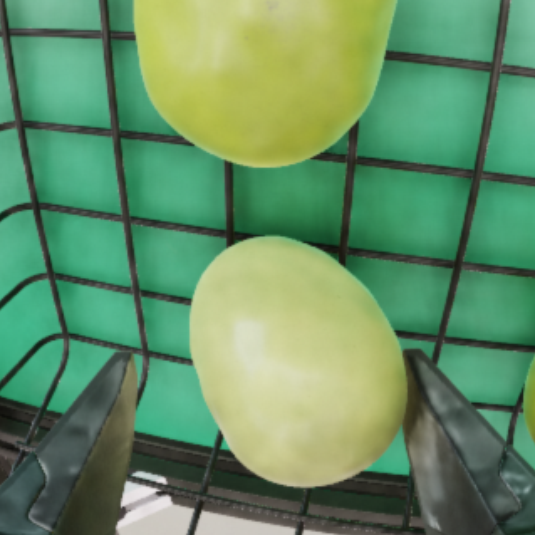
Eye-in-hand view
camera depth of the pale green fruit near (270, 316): 11.5 centimetres
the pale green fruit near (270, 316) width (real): 4.0 centimetres
